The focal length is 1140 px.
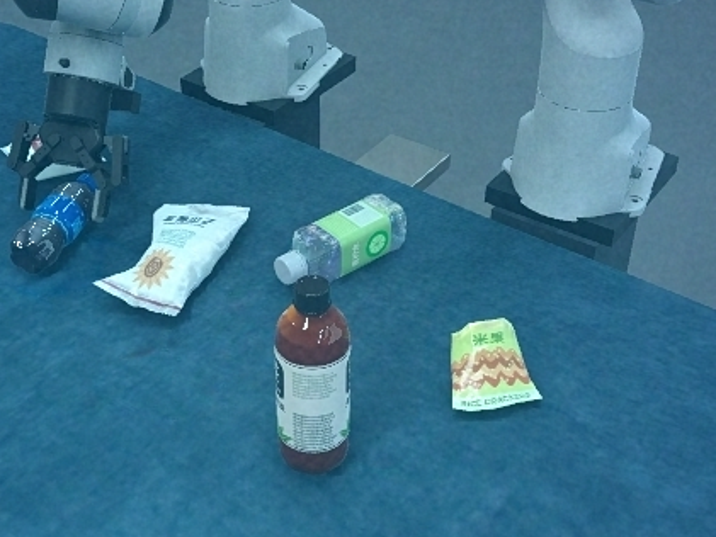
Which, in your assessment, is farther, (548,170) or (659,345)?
(548,170)

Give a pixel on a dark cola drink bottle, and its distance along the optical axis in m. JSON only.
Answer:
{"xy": [77, 201], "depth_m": 1.334}

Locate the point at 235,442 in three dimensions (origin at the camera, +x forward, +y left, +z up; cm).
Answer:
(108.9, 11.8, -16.8)

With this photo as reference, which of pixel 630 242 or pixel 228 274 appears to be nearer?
pixel 228 274

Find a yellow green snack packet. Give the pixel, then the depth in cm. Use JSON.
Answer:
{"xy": [492, 354], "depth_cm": 114.0}

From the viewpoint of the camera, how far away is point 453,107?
3.15m

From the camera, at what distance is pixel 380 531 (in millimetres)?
1007

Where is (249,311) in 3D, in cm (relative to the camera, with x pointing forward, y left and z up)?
(124.9, 12.0, -4.8)

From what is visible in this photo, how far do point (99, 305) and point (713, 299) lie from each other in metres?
1.62

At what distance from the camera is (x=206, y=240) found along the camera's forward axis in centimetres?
129.4

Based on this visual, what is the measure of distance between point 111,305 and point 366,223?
300 mm

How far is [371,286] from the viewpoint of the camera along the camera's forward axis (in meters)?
1.29

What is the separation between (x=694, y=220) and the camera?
2.72 metres

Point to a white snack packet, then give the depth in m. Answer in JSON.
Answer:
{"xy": [157, 272], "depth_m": 1.247}

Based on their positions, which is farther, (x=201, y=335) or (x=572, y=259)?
(x=572, y=259)

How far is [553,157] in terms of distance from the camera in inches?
52.94

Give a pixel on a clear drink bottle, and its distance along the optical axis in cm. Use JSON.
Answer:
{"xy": [349, 237], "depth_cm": 127.2}

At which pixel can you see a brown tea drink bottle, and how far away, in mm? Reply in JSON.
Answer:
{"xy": [327, 340], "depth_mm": 961}

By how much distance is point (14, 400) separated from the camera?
1.13 metres

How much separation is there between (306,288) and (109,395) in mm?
299

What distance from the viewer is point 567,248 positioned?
1385mm

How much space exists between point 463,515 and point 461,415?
128mm
